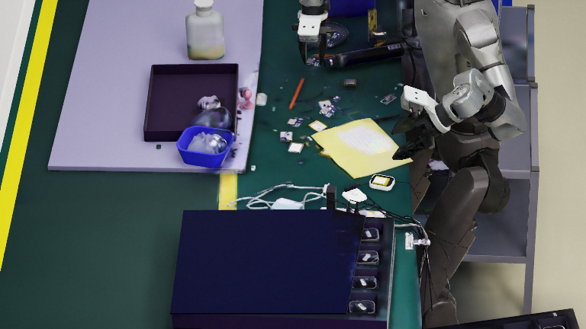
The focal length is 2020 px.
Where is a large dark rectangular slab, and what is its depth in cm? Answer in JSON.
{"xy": [231, 268], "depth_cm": 383.1}
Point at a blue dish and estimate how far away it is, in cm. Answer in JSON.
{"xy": [204, 161], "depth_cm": 422.0}
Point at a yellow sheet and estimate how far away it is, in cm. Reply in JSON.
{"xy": [359, 144], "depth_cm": 431.2}
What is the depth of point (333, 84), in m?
4.52
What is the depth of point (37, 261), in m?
3.98
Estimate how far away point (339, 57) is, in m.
4.57
